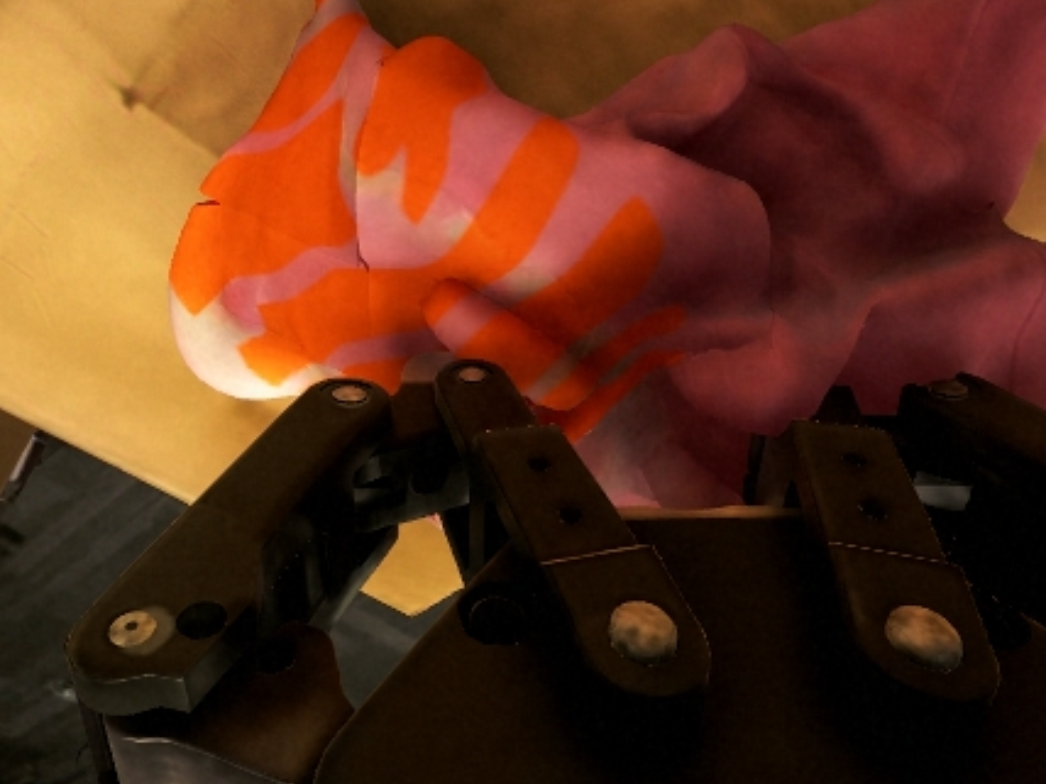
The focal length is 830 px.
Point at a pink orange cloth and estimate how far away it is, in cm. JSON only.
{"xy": [829, 142], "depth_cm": 15.1}
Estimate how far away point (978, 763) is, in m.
0.071
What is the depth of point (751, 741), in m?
0.073
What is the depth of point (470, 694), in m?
0.078
